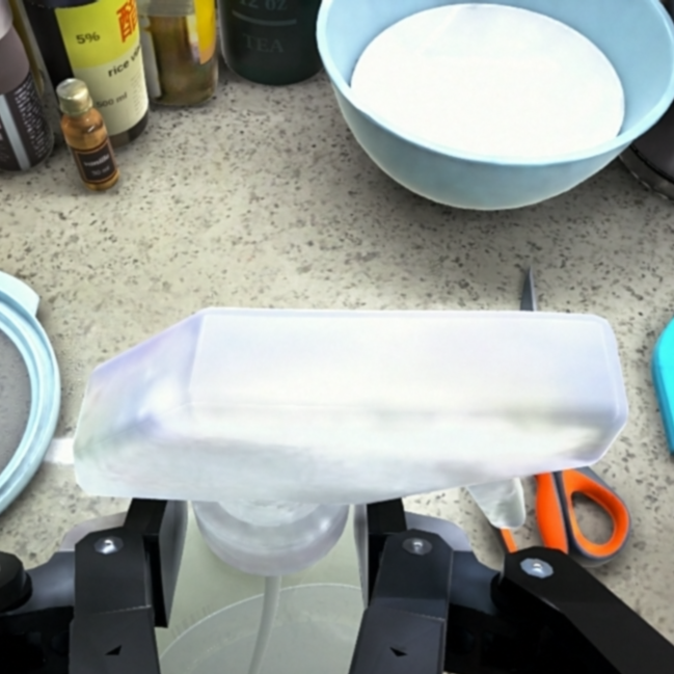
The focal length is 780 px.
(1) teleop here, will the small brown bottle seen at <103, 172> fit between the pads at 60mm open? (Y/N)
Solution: Y
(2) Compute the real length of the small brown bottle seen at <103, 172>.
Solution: 75mm
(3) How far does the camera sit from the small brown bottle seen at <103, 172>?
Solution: 523mm
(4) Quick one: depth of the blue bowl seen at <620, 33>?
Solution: 511mm
